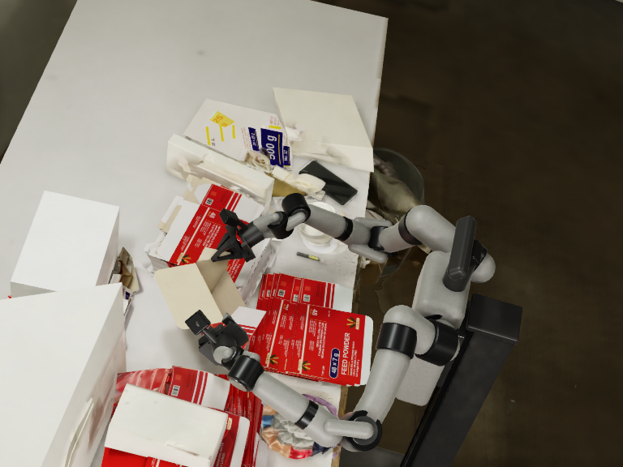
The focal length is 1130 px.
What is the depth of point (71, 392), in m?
2.434
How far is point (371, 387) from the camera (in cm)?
249.9
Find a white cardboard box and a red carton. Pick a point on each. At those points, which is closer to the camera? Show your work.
White cardboard box: pixel (182, 427), depth ≈ 255.9 cm
Red carton: pixel (324, 337), depth ≈ 303.6 cm
Compare the depths: 255.9 < 303.6
Closer: white cardboard box
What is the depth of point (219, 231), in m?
3.131
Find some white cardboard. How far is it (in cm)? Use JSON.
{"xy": [320, 113], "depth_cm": 354.4}
